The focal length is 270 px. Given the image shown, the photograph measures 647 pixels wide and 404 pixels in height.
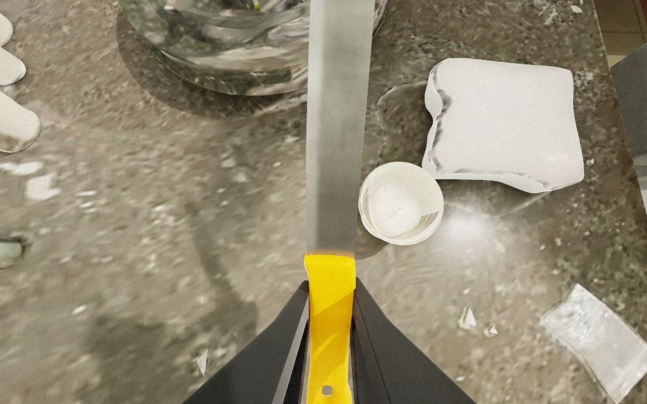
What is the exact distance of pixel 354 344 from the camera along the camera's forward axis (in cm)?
9.4

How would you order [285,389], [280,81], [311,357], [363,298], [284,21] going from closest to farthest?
[285,389] < [363,298] < [311,357] < [284,21] < [280,81]

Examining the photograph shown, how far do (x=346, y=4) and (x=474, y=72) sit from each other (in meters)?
0.22

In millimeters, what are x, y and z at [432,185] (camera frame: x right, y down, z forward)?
(79, -12, 194)

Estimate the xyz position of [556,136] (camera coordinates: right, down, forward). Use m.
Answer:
(0.190, -0.054, 0.218)

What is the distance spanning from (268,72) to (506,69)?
0.668 ft

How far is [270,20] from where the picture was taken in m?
0.20

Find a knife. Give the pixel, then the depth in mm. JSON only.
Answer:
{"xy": [330, 106], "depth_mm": 71}

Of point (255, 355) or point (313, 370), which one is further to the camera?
point (313, 370)

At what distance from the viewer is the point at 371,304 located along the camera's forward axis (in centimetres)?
8.4

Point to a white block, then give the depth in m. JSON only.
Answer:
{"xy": [476, 121], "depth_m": 0.221}

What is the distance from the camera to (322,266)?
90 millimetres

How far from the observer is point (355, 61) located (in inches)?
2.60

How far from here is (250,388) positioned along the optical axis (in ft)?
0.17

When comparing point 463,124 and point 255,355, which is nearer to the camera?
point 255,355

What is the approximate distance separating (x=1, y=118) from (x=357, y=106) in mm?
317

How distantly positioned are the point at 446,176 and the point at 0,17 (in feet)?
1.52

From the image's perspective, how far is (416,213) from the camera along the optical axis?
200 millimetres

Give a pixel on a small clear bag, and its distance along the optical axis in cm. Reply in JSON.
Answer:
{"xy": [609, 334], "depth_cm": 20.9}

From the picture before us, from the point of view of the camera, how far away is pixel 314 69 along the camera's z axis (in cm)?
6.8
